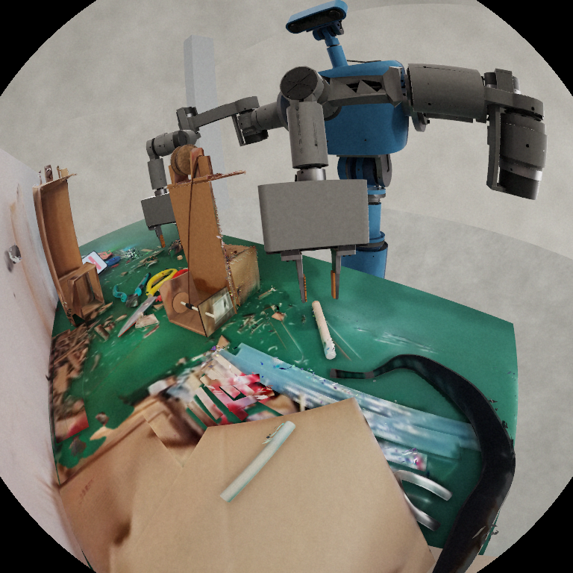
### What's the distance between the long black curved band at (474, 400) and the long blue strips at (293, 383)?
0.203 meters.

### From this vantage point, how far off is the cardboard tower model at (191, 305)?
0.343 meters.

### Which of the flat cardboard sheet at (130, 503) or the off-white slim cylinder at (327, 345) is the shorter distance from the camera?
The flat cardboard sheet.

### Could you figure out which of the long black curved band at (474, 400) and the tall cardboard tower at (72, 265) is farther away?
The tall cardboard tower.

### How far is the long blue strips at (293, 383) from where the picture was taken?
0.254 meters.

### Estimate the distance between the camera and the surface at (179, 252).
0.681 meters.

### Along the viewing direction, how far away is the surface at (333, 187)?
0.264 meters.

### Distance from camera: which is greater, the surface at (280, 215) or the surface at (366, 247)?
The surface at (366, 247).

